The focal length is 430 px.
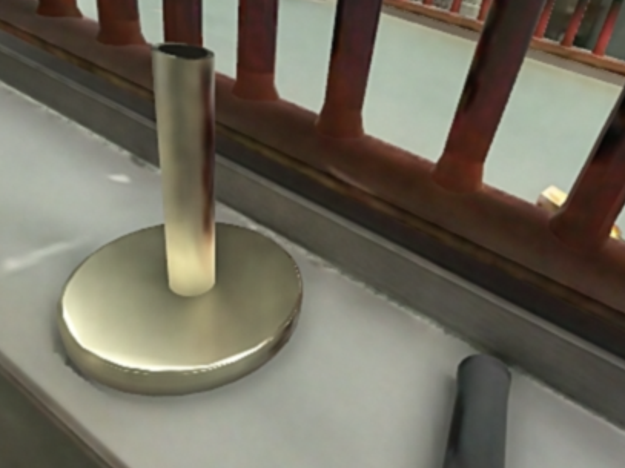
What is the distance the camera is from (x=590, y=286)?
124 millimetres

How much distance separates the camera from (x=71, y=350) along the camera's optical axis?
4.68 inches

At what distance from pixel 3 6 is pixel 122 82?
11.9 centimetres

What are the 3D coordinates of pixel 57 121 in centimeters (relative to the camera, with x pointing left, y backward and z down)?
(11.7, -23.0, -5.5)

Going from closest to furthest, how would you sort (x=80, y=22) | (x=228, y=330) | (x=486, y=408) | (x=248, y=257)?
(x=486, y=408) < (x=228, y=330) < (x=248, y=257) < (x=80, y=22)

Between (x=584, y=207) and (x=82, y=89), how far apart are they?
221mm

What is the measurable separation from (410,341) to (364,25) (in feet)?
0.385

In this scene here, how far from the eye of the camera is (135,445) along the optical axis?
0.106m

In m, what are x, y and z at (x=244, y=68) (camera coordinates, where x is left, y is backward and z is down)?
(0.028, -0.202, -0.076)

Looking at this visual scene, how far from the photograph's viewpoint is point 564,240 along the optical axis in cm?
13.6

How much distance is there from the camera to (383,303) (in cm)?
14.7

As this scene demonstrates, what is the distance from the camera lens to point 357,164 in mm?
170

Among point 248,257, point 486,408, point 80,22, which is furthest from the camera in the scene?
point 80,22

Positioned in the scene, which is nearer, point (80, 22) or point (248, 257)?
point (248, 257)

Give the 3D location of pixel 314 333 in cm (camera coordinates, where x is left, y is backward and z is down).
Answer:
(-0.3, -13.4, 3.0)

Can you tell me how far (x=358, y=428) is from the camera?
4.35 inches

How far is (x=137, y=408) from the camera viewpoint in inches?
4.43

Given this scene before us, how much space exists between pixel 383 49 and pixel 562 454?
1.593 feet

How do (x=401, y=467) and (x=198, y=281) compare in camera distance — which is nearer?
(x=401, y=467)

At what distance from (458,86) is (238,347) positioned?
386 mm

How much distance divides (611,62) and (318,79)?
0.517 metres

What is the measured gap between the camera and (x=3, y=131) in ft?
0.710
